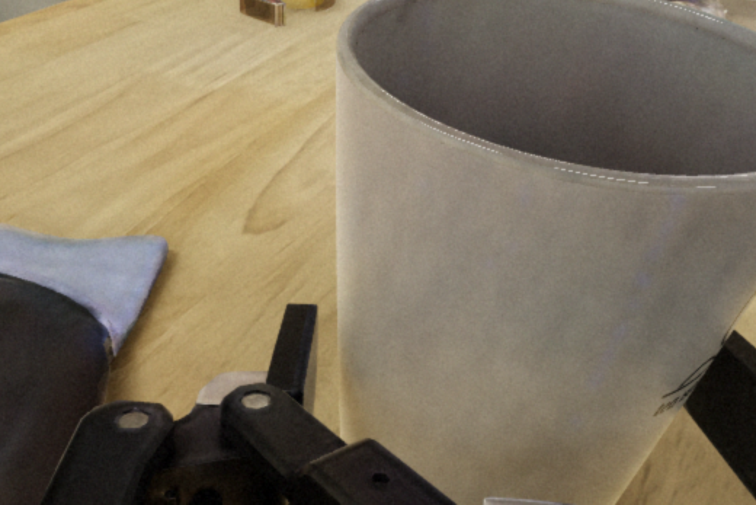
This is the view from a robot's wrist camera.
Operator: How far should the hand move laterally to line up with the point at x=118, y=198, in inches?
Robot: left 5.4 in
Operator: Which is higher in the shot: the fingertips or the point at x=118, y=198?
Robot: the point at x=118, y=198
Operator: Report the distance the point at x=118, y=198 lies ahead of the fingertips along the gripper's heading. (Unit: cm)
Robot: 12.5 cm
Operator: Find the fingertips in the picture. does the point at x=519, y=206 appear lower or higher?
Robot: higher
